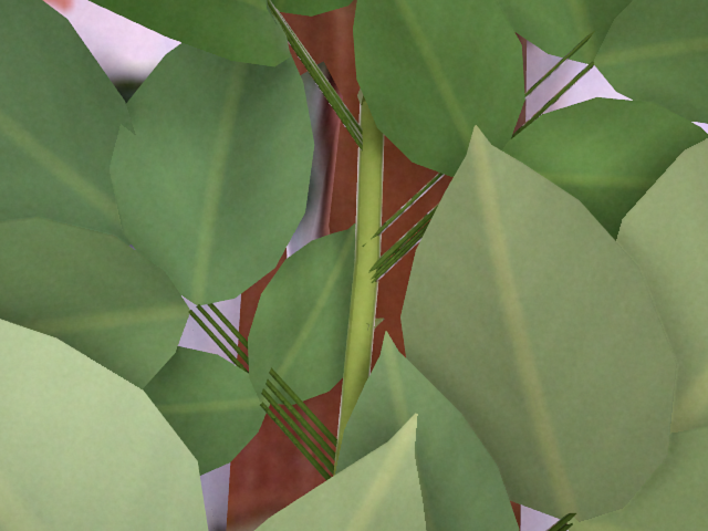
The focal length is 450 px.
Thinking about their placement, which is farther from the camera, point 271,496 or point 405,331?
point 271,496

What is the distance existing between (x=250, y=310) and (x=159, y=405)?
52 mm

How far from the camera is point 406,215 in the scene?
121 millimetres

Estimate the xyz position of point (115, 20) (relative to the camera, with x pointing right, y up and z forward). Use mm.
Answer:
(-74, 76, 139)

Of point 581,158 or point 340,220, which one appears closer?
point 581,158

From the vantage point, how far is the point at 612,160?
66mm

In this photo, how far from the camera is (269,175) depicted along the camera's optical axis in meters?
0.063

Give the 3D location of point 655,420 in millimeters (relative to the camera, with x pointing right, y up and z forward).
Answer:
(32, -17, 48)

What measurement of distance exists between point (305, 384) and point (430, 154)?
1.61 inches

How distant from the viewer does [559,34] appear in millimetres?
74

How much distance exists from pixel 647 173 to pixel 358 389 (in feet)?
0.172

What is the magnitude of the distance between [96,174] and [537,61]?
0.411 ft

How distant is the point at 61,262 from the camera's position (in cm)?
6.1

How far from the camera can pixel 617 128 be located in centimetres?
6.5

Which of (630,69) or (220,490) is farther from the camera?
(220,490)

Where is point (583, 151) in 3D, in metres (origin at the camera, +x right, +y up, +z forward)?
(0.034, 0.017, 0.066)

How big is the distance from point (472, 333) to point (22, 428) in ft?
0.178

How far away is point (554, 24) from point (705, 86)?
24mm

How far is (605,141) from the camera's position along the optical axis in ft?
0.214

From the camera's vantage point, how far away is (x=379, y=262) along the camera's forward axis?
7.1cm

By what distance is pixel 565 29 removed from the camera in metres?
0.074
